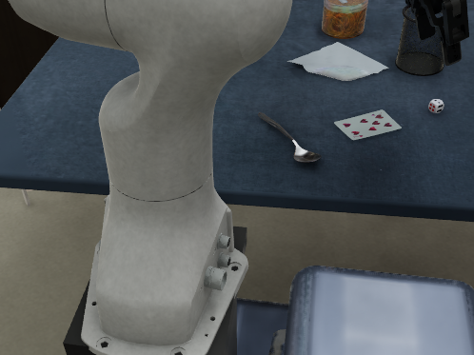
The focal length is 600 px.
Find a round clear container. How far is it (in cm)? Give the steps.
Position in the image: (329, 27)
Opposite edges: (321, 22), (364, 23)
Apparent size = √((364 - 321)² + (23 - 22)²) = 43 px
True size ≈ 7.9 cm
Depth = focal length × true size / apparent size = 600 × 7.9 / 43 = 110.2 cm
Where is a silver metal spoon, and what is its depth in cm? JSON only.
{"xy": [301, 153], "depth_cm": 88.9}
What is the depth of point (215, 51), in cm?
45.5
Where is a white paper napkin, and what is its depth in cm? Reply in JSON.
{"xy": [333, 58], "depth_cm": 108.9}
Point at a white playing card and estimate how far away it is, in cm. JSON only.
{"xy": [353, 130], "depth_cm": 92.4}
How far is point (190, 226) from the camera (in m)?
0.612
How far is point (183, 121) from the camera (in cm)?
53.0
